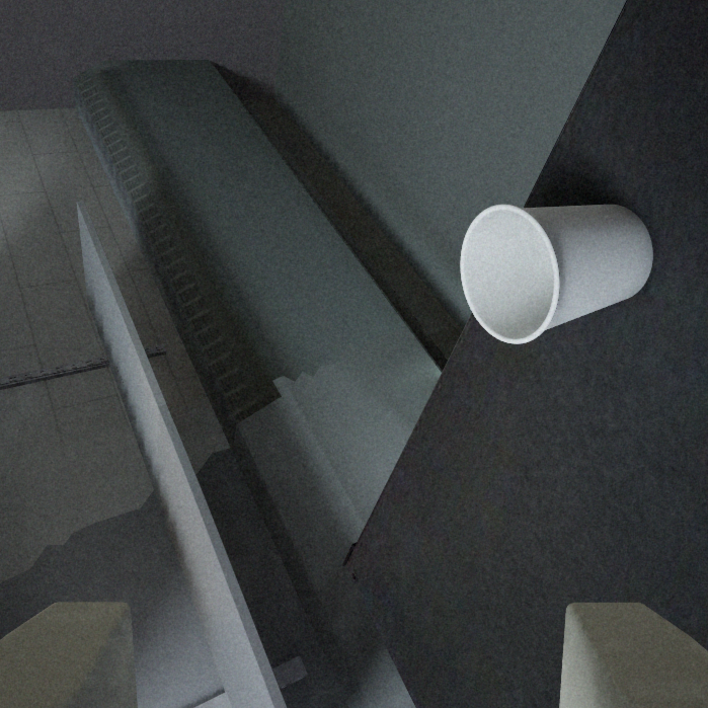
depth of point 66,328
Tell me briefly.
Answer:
Depth: 1.578m.
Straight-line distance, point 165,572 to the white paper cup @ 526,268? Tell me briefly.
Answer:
Around 1.028m, point to point.
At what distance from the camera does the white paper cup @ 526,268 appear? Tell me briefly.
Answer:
Its depth is about 0.436m.
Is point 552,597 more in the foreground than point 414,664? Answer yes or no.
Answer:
yes
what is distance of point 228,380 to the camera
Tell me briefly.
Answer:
About 1.418m from the camera.
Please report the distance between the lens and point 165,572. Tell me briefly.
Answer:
Its depth is about 1.223m.
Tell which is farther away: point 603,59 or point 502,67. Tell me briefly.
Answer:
Point 502,67, I'd say.
